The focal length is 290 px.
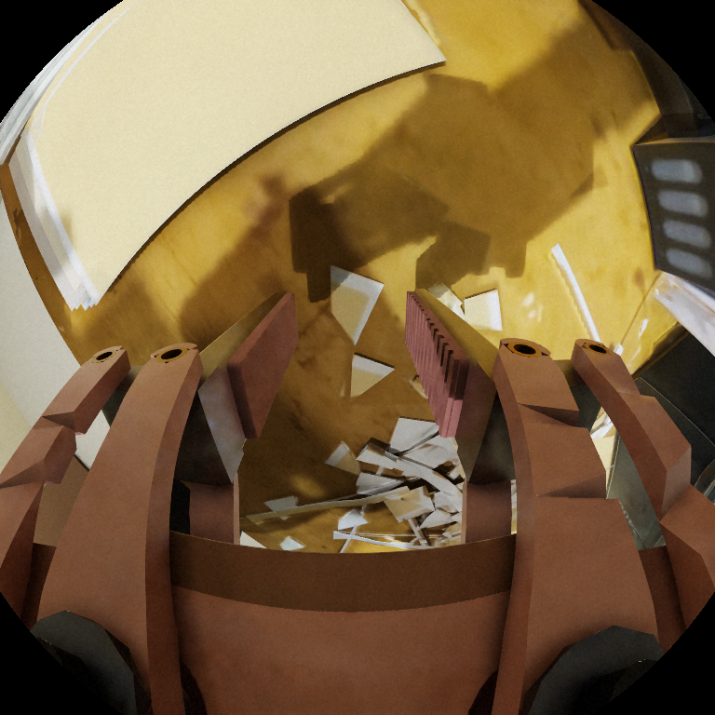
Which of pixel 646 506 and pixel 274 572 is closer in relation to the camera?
pixel 274 572

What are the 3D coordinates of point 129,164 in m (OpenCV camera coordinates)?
(-0.108, -0.091, 0.088)

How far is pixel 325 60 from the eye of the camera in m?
0.074

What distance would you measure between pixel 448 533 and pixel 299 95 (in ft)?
0.998

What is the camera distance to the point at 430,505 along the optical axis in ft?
0.594

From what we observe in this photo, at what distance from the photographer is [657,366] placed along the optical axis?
0.139 m

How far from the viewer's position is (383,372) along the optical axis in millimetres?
148

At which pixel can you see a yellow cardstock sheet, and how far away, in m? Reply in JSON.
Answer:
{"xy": [193, 94], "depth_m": 0.077}

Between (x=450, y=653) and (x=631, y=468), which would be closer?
(x=450, y=653)

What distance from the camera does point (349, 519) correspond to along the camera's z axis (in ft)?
0.678

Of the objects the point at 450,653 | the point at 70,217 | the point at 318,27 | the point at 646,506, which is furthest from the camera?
the point at 646,506

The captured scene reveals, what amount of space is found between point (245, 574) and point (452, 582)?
1.6 cm

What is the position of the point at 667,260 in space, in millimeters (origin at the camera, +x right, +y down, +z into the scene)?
(191, -60, 102)

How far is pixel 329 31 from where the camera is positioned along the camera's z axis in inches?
2.62

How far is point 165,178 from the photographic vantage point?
0.094 m

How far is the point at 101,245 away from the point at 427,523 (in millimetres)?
286

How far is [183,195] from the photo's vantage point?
0.099 meters

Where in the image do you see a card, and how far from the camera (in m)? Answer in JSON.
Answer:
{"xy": [69, 276], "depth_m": 0.112}

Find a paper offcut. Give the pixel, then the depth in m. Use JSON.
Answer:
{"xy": [353, 307], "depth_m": 0.133}

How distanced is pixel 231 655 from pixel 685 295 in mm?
246
